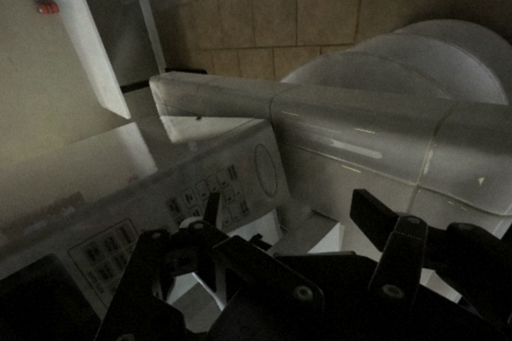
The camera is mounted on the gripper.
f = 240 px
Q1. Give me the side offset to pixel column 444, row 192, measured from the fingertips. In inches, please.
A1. right 5 inches

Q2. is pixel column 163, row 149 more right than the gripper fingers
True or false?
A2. false

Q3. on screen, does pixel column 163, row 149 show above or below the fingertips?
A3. above

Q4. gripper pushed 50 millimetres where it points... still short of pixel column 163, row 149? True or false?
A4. true

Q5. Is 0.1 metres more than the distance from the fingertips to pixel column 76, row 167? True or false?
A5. false

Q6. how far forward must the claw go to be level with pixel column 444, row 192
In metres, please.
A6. about 0.01 metres

